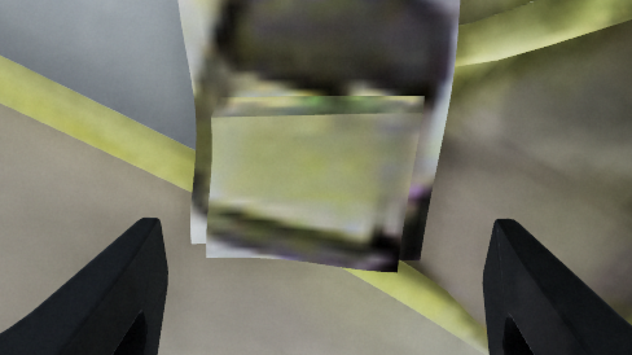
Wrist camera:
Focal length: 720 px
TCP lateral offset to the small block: 0.004 meters right.
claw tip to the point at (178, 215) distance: 0.039 meters.
